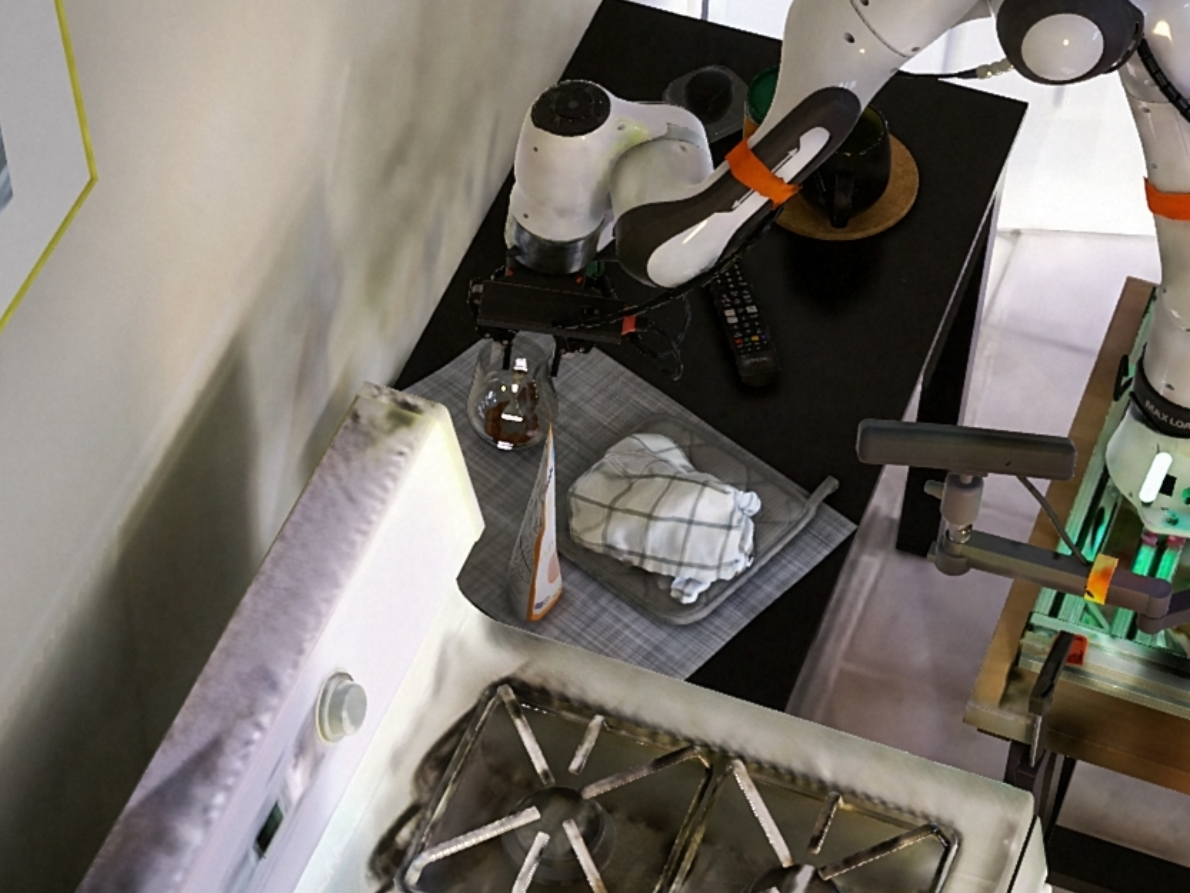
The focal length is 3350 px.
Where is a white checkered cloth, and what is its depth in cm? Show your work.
Location: (665, 532)
Edges: (585, 473), (752, 561)
Apparent span = √((752 - 585)² + (561 - 473)²) = 189 px
True span ≈ 18.3 cm
Distance = focal length · true span / apparent span = 3350 · 18.3 / 189 = 324.4 cm
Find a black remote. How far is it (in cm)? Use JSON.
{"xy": [752, 357], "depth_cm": 343.9}
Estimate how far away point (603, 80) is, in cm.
374.6
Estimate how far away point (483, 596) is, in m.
3.258
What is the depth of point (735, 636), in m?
3.229
